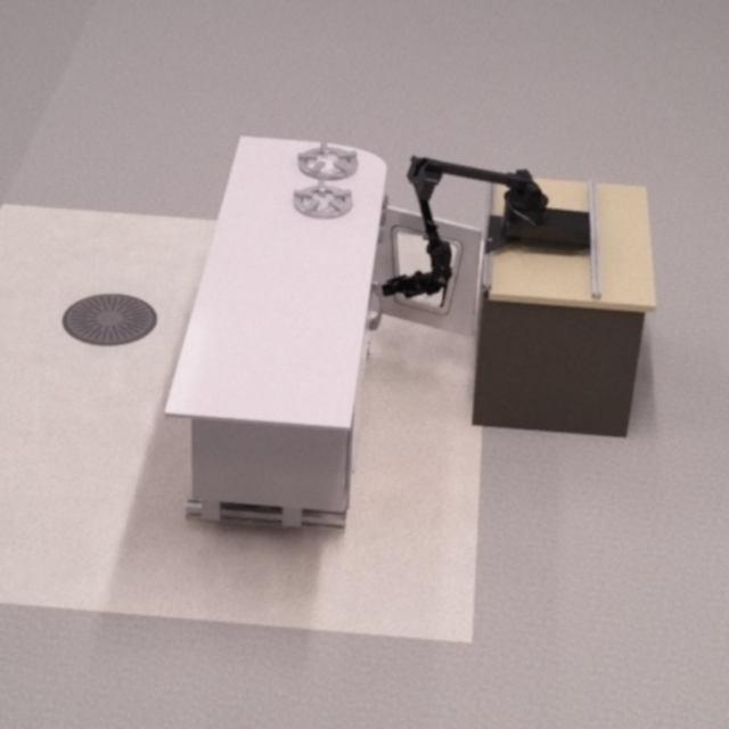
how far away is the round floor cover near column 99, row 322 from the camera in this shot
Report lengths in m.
The range from the camera to the round floor cover near column 99, row 322 is 4.71 meters.
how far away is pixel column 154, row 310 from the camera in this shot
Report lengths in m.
The range from the camera to pixel column 154, row 310 is 4.77 meters.
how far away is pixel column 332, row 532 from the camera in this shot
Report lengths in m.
The range from the camera to pixel column 332, row 532 is 4.10 meters.
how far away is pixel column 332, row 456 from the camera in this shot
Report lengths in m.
The range from the camera to pixel column 332, row 456 is 3.93 meters.
